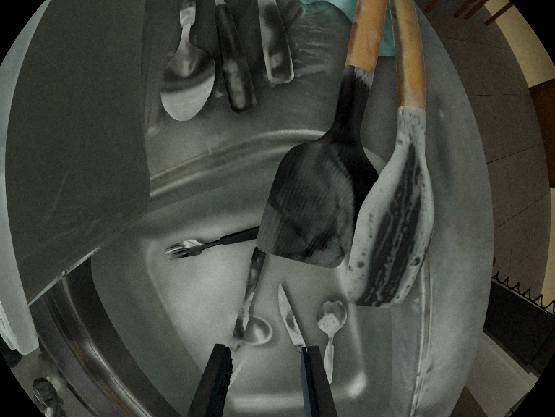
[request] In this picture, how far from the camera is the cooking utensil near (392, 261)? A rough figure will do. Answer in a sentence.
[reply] The cooking utensil near (392, 261) sits about 12 cm away.
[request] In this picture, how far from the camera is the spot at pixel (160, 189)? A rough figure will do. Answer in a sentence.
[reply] The spot at pixel (160, 189) sits about 13 cm away.
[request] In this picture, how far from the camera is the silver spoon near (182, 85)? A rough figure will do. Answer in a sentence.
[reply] The silver spoon near (182, 85) sits about 12 cm away.
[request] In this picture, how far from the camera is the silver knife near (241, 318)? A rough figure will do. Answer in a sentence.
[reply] The silver knife near (241, 318) sits about 27 cm away.
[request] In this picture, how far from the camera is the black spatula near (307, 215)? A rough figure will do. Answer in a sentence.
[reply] The black spatula near (307, 215) sits about 13 cm away.
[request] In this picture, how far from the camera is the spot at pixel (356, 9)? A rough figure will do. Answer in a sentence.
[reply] The spot at pixel (356, 9) sits about 9 cm away.
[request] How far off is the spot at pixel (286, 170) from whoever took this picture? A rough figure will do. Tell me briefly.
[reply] Estimated at 12 cm.
